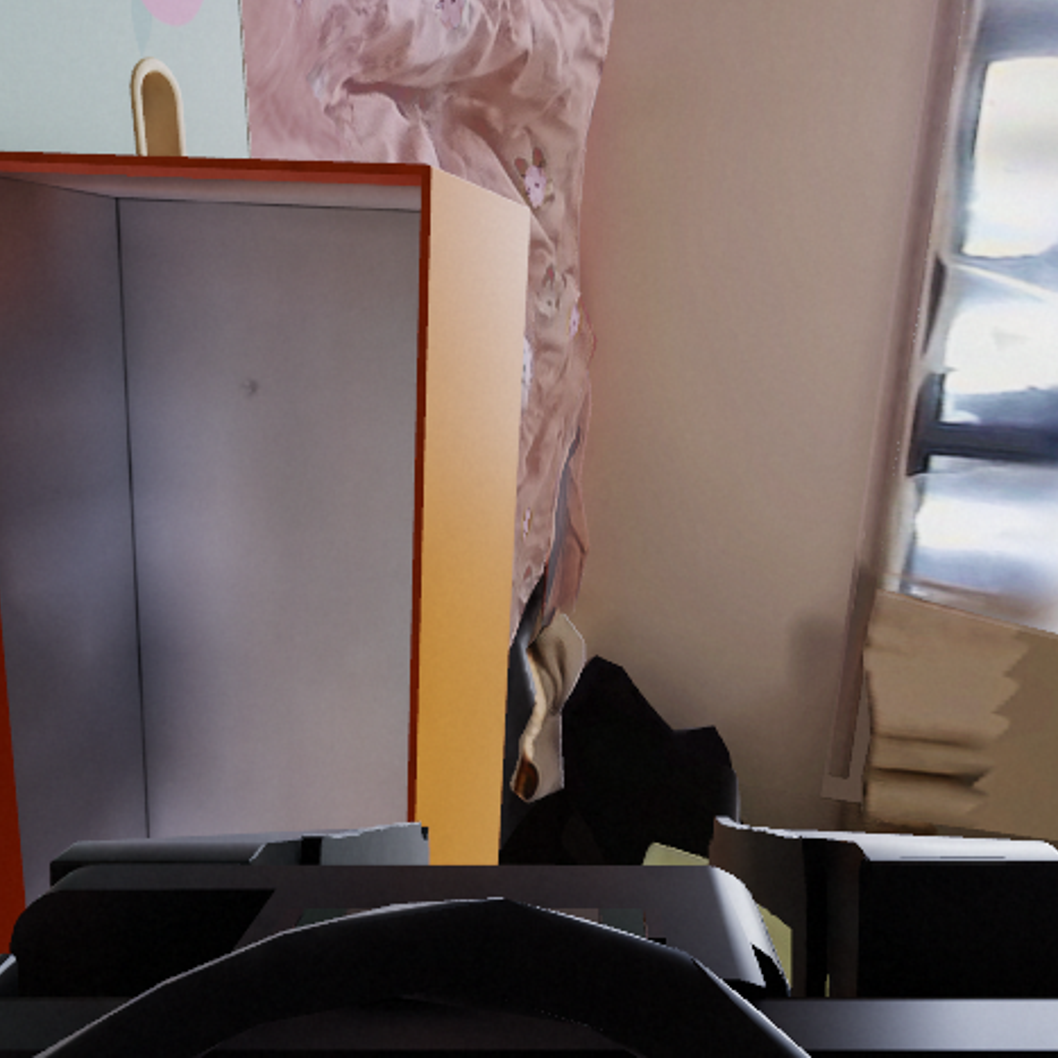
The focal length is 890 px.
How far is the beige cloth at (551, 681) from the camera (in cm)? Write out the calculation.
Actual size ≈ 29.9 cm
Endpoints: (538, 799), (560, 614)
Size in pixels = √((560 − 538)² + (799 − 614)²) = 186 px
Depth = focal length × actual size ÷ size in pixels = 890 × 29.9 ÷ 186 = 143.1 cm
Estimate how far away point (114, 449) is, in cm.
27.0
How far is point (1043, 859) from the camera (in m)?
0.090
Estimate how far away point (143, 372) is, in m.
0.270
